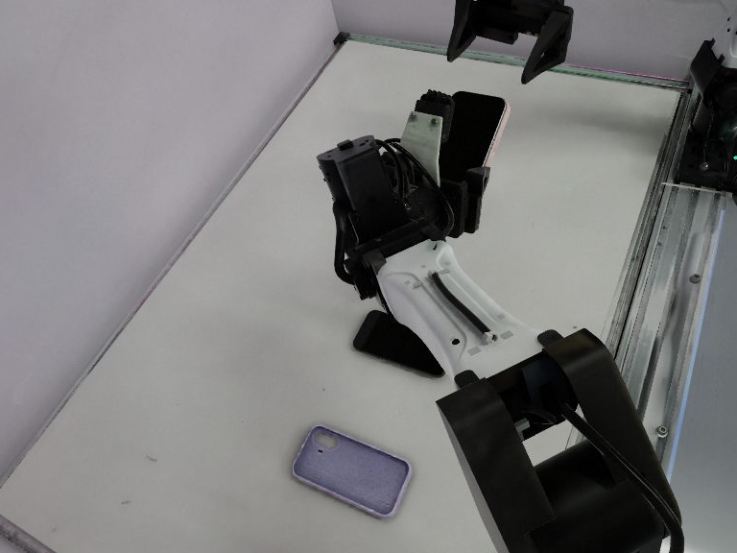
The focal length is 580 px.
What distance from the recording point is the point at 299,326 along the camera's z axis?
91.1cm

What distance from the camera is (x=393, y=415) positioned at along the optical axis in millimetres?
801

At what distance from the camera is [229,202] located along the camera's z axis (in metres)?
1.096

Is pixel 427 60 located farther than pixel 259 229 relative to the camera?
Yes

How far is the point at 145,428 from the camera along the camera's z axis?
86.3cm

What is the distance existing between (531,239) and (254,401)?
493 millimetres

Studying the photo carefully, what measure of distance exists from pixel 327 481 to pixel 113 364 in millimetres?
413

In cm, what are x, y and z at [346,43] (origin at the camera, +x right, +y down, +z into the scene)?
(-4.8, -52.4, 131.2)

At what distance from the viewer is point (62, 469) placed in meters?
0.851

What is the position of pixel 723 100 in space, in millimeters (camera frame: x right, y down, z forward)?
(511, -254, 822)

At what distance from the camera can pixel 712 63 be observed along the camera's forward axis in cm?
81.2

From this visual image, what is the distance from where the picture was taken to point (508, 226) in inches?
37.17

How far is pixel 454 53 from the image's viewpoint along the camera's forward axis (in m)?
0.688

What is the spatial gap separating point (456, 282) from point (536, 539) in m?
0.170

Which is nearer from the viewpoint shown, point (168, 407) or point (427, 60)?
point (168, 407)

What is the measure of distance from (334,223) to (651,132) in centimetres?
57.5

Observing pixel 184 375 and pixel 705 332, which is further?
pixel 184 375
